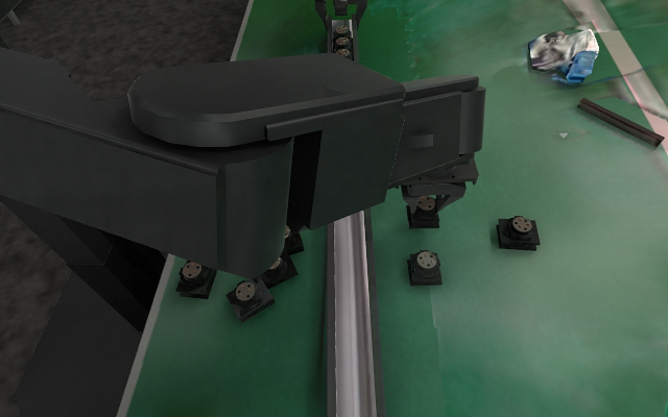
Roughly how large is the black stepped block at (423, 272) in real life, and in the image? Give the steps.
Actual span ≈ 5.1 cm
Opposite edges: (422, 250), (425, 285)
Apparent span = √((425 − 422)² + (285 − 250)²) = 35 px
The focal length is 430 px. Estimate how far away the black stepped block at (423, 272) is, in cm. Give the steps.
Distance from the camera = focal length × actual span / apparent span = 430 × 5.1 / 35 = 62.7 cm
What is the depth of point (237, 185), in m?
0.222
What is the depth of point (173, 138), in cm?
21.3
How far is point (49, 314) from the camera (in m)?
1.451
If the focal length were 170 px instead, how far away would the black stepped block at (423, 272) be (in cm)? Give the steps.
Distance from the camera = focal length × actual span / apparent span = 170 × 5.1 / 35 = 24.8 cm
